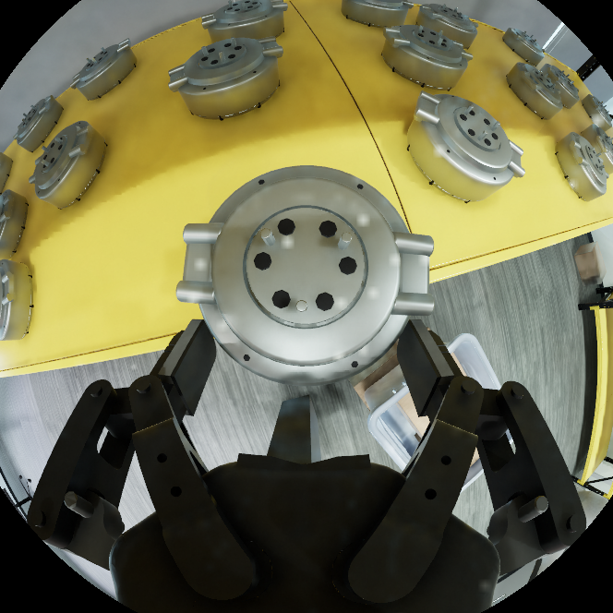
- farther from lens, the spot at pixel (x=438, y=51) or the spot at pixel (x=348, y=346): the spot at pixel (x=438, y=51)
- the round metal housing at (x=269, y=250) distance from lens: 9 cm
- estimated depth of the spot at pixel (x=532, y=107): 17 cm
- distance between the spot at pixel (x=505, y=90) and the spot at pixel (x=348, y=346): 41 cm
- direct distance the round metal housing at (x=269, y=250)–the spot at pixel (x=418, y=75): 25 cm
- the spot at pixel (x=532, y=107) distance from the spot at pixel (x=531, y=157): 11 cm
